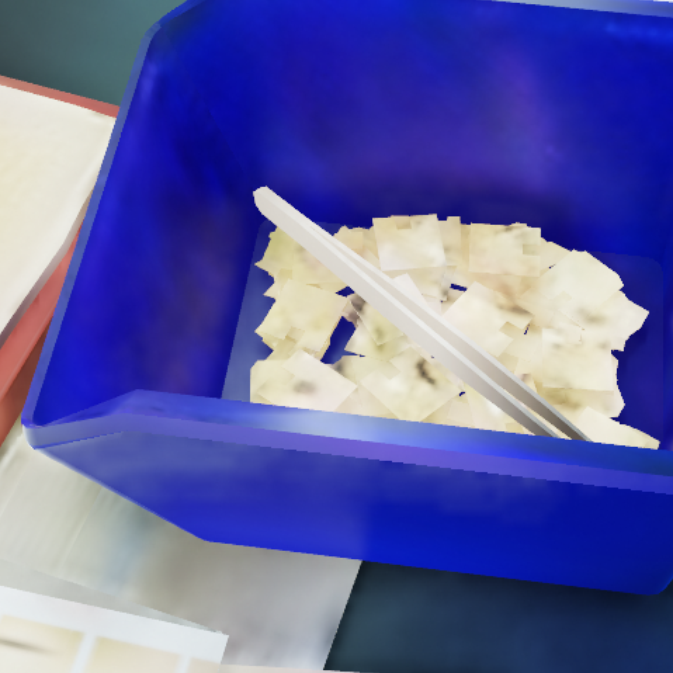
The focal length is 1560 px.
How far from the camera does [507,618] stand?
304 mm

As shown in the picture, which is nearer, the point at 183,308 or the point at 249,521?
the point at 249,521

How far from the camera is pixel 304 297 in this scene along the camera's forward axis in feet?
1.117

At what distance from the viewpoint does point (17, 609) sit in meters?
0.296

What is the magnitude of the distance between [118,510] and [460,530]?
0.238 feet

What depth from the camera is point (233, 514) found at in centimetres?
29.6

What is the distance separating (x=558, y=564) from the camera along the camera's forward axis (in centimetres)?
29.6

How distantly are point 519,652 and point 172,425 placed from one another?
8.9 cm

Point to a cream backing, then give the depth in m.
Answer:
(506, 257), 0.345 m

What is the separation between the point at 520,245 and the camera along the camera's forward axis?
0.348 meters

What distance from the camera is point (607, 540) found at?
0.924 feet

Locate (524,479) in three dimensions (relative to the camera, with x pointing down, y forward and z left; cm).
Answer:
(2.4, 26.2, -3.2)

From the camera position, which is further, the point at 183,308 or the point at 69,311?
the point at 183,308

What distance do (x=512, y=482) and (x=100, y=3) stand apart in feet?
0.696

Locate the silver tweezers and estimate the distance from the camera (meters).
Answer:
(467, 356), 0.319 meters

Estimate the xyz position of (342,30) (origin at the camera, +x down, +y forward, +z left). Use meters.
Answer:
(-0.065, 0.329, -0.001)

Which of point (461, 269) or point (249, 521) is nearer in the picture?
point (249, 521)

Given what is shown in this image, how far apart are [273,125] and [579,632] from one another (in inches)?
5.08

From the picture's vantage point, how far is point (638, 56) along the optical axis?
12.75 inches
